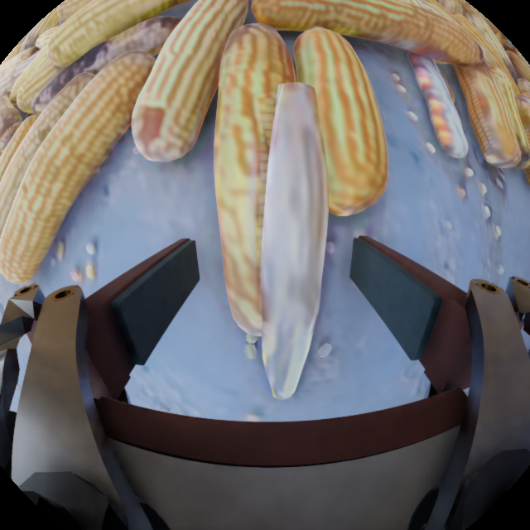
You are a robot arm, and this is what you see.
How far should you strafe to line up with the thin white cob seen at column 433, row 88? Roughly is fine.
Right by 13 centimeters.
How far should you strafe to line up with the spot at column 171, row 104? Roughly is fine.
Left by 5 centimeters.
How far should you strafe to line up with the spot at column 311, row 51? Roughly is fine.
Right by 2 centimeters.
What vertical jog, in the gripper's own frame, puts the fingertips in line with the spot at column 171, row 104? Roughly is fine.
The gripper's vertical error to the spot at column 171, row 104, expressed in its own frame, is 8 centimeters up.
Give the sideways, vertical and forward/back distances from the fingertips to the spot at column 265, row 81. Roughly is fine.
Left by 0 centimeters, up by 9 centimeters and forward by 1 centimeter.
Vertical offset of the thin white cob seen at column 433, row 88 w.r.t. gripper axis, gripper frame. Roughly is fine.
Up by 13 centimeters.
